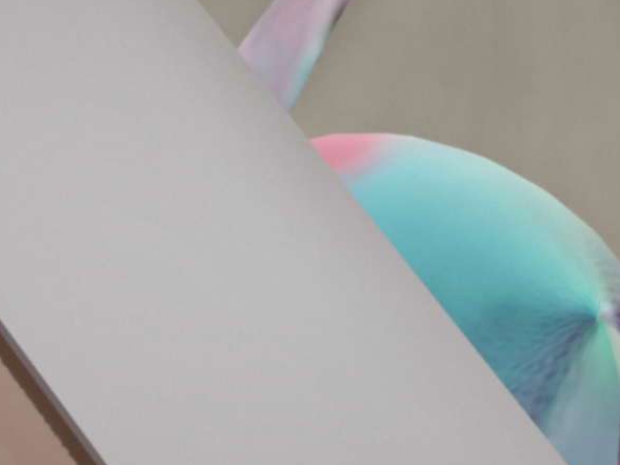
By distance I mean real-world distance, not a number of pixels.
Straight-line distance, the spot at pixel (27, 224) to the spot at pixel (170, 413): 17 millimeters.
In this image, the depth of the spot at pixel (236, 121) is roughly 271 millimeters.
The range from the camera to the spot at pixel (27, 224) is 237 millimeters.
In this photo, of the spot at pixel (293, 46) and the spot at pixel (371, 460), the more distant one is the spot at pixel (293, 46).
